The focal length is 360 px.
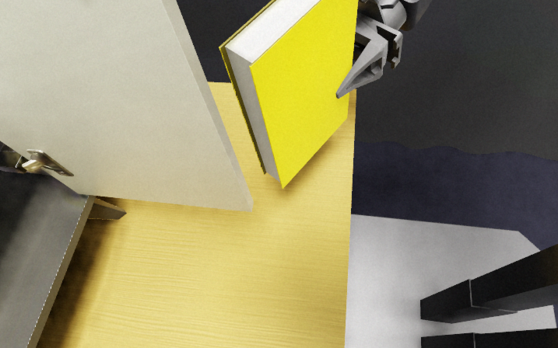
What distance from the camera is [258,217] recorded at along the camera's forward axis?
61.8cm

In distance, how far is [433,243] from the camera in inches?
42.00

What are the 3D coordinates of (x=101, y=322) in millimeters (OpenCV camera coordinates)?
(-275, 231, 566)

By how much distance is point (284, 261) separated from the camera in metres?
0.583

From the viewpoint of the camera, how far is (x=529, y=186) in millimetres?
1363

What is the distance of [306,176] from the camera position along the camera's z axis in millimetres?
643

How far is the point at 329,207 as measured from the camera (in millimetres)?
615

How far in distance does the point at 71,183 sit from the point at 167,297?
0.743ft

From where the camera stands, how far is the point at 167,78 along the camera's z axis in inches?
9.89

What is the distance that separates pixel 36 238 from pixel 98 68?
0.360 meters

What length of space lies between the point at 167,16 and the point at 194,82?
5.5 centimetres

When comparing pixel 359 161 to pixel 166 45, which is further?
pixel 359 161

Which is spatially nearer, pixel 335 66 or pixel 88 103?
pixel 88 103

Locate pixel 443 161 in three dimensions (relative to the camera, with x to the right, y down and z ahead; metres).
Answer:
(0.650, -0.051, 1.435)

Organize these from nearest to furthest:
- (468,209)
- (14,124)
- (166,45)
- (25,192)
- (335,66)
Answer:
1. (166,45)
2. (14,124)
3. (335,66)
4. (25,192)
5. (468,209)

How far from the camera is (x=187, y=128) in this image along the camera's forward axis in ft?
1.016

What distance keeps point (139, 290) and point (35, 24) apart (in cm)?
46.1
